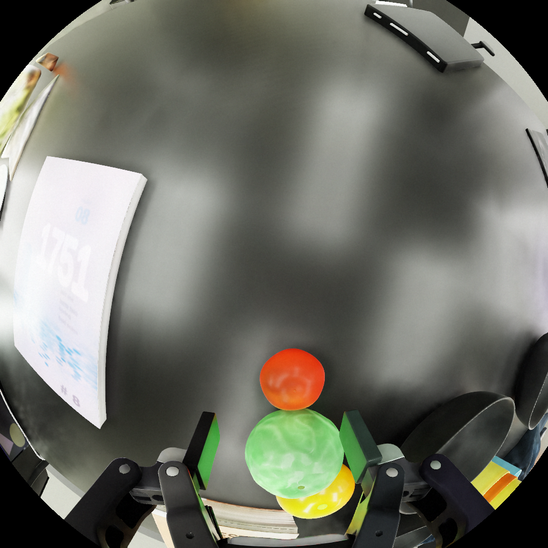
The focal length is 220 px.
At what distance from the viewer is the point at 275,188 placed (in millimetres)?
172

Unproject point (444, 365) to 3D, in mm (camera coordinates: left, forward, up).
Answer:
(-180, 172, -96)

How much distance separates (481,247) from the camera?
0.171 m

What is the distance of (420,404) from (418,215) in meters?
0.195

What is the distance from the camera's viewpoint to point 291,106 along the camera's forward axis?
171 mm

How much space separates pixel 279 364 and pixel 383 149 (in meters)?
0.209

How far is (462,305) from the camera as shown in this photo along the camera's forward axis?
17.2 centimetres

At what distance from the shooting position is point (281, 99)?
171 millimetres

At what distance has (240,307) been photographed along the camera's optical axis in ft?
0.566

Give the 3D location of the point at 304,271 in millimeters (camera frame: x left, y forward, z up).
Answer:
(-24, 172, 2)

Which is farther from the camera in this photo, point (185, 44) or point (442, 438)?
point (185, 44)

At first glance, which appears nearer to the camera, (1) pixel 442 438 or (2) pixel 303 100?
(1) pixel 442 438

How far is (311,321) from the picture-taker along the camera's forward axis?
172 millimetres

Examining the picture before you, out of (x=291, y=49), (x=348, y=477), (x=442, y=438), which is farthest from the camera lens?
(x=291, y=49)

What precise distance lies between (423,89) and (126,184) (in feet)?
1.186

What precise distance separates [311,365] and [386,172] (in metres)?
0.176

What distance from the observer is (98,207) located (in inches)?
6.15
